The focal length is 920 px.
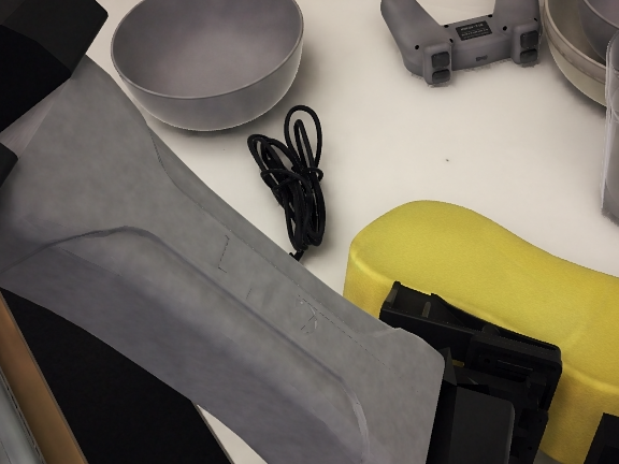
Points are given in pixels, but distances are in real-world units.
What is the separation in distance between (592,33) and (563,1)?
0.088 metres

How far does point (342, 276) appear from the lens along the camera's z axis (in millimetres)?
699

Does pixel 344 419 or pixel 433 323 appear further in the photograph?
pixel 433 323

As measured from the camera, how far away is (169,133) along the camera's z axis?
822 millimetres

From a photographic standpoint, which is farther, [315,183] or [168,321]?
[315,183]

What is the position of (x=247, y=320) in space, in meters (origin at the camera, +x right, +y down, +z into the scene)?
(-0.020, 0.028, 0.294)

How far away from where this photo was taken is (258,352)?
29.5cm

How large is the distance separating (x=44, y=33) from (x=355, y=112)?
0.564 m

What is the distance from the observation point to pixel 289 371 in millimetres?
301

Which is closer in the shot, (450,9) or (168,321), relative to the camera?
(168,321)

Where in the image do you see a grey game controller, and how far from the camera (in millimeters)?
[474,48], 817 millimeters

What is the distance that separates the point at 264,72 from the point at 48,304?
0.586m

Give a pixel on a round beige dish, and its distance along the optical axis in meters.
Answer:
(584,77), 0.750 meters

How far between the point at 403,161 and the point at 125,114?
507 mm

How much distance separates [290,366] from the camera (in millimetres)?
302

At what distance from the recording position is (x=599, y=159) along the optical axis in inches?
29.43

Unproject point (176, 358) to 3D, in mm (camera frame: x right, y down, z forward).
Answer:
(-44, 42, 304)

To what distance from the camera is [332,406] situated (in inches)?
12.21

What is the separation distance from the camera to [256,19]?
870 mm
